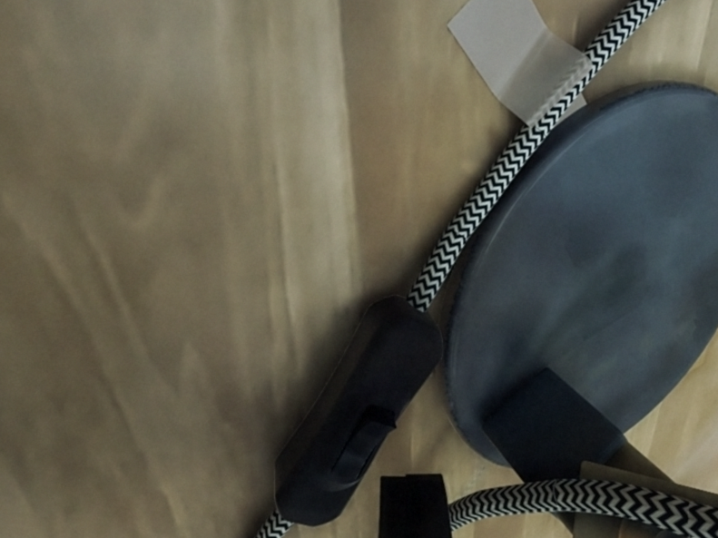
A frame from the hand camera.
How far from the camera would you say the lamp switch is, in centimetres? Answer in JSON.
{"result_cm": 10.4}
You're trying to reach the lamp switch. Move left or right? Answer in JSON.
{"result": "left"}
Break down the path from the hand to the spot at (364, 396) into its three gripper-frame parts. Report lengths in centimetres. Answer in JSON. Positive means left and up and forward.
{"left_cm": 1.1, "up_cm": 1.9, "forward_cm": 1.7}
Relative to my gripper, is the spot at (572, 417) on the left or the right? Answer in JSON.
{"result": "right"}
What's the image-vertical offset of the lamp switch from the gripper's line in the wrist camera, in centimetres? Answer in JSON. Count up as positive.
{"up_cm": 0.3}
